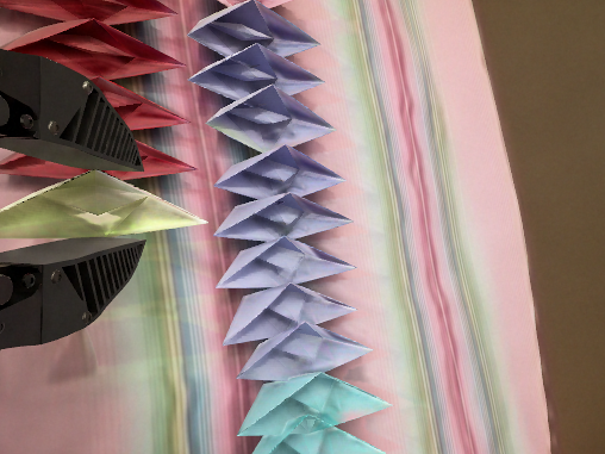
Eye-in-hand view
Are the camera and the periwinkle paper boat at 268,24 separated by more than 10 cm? Yes
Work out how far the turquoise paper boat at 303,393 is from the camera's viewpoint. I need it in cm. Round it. Approx. 23 cm
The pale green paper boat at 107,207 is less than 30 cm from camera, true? Yes
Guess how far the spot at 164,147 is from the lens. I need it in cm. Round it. Approx. 24 cm
